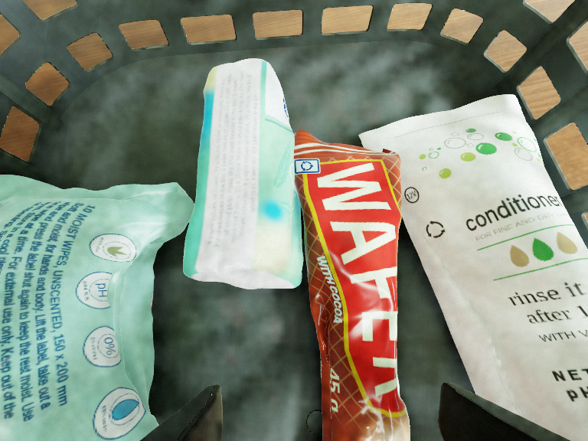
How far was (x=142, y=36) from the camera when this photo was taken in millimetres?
206

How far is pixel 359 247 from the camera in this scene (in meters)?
0.09

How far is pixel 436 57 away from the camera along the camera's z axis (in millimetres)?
148

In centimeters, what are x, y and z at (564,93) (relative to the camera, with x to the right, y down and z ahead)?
(11.2, -5.2, 10.8)

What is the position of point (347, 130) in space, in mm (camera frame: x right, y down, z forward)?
(30, -49, 144)

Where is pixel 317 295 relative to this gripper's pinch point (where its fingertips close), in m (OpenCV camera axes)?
(-0.002, -0.024, 0.027)

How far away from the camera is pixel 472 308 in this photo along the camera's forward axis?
0.10 metres

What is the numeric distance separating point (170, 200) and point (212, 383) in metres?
0.07

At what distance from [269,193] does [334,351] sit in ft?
0.20

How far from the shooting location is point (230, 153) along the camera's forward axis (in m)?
0.08

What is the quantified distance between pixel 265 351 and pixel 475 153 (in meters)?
0.12

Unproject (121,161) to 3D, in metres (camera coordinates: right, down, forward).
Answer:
(-0.091, -0.031, 0.137)

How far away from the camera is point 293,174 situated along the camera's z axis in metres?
0.09

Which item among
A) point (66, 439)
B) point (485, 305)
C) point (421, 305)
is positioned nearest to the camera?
point (66, 439)

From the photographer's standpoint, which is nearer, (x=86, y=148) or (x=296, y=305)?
(x=296, y=305)

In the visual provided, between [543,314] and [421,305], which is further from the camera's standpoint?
[421,305]

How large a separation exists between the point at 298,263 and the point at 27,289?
0.08 metres

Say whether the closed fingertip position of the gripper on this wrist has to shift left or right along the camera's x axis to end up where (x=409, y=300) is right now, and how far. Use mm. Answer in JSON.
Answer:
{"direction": "right", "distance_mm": 40}

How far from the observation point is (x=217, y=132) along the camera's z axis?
81 mm

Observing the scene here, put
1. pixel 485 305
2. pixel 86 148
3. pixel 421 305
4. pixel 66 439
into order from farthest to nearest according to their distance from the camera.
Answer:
pixel 86 148 → pixel 421 305 → pixel 485 305 → pixel 66 439

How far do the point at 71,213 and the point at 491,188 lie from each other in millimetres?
136

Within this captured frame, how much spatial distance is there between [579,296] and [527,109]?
0.09 meters

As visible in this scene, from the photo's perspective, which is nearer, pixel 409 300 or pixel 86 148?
pixel 409 300

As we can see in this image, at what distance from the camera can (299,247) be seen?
0.10 meters

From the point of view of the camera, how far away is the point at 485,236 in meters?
0.09

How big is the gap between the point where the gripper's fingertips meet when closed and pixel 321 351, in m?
0.02
